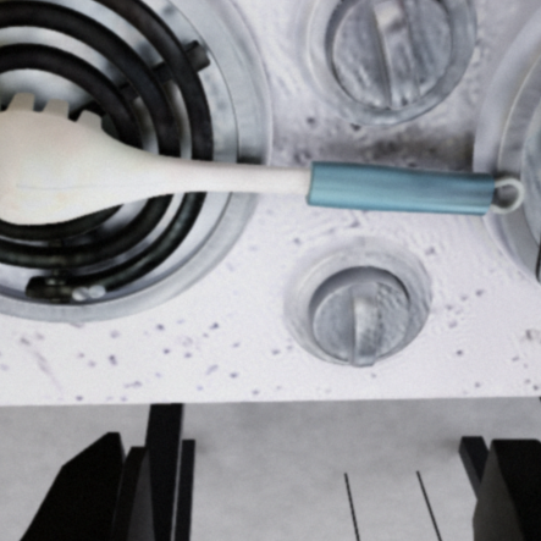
### Compute the depth of pixel x=462, y=272 in camera coordinates.
(A) 43.7 cm (B) 25.5 cm
B

### Which is closer: the stove knob at x=346, y=304, the white pasta spoon at x=36, y=167?
(A) the stove knob (B) the white pasta spoon
B

### In terms of depth, which comes first from the camera: pixel x=464, y=307 or pixel x=139, y=258?
(A) pixel x=139, y=258 (B) pixel x=464, y=307
A

### Pixel x=164, y=437 nearer to the lens than pixel x=482, y=58?
(A) Yes (B) No
B

### Estimate the distance between the camera and pixel x=507, y=49.
(A) 21.5 cm (B) 37.3 cm
A

